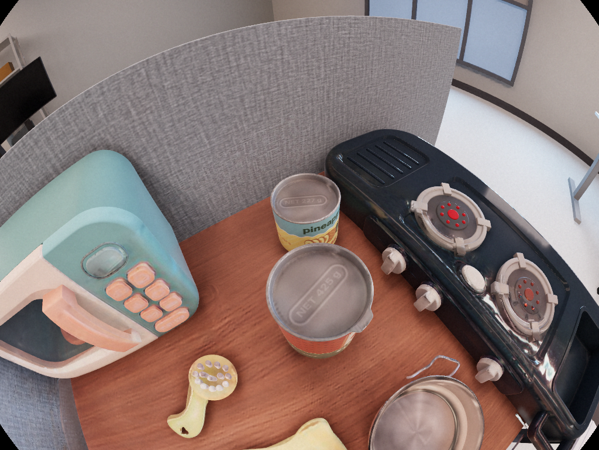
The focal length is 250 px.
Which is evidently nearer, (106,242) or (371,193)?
(106,242)

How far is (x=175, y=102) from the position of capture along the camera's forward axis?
0.587ft

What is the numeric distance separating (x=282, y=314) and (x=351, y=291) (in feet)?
0.149

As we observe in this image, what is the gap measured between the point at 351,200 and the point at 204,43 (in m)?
0.208

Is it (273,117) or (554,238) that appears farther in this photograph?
(554,238)

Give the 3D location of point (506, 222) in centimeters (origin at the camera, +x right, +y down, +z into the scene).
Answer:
(23.1, -0.3, 20.8)

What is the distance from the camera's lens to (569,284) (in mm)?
146

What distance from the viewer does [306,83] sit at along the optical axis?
0.237m

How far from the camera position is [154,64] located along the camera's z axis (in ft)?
0.477

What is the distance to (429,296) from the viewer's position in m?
0.179

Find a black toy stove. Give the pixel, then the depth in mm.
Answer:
(470, 282), 169 mm

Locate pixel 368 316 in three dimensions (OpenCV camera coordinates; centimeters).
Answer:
(3.9, 5.2, 13.1)

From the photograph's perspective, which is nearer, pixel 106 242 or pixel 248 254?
pixel 106 242

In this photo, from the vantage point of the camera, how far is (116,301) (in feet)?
0.468

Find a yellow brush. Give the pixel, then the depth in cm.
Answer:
[211,379], 15.0 cm

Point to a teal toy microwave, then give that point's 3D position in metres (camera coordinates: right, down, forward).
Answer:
(112,293), at (-0.130, 0.047, 0.133)

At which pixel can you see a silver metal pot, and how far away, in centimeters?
[426, 401], 15.2 centimeters

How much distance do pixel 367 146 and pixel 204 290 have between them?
25.7cm

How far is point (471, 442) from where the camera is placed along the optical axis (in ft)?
0.347

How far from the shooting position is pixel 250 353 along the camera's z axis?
195 mm

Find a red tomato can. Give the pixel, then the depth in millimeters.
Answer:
(319, 312), 143 millimeters

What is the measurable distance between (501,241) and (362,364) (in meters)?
0.184
